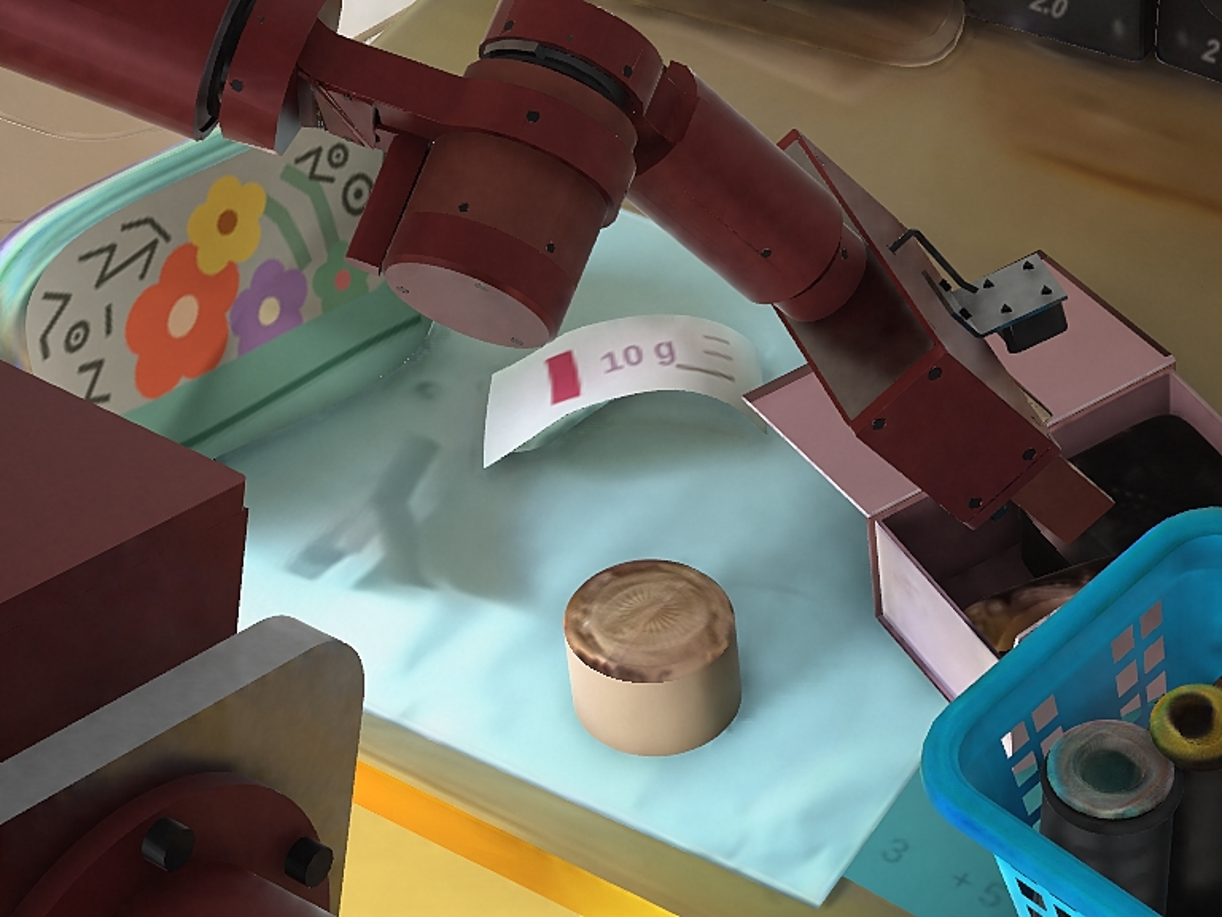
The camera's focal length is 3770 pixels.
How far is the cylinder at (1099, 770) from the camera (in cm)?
130.6
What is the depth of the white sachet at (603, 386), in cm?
159.6
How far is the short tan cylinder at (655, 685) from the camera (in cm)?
147.4
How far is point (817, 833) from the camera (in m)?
1.437
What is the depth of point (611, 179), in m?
1.191
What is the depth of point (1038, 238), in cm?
165.3
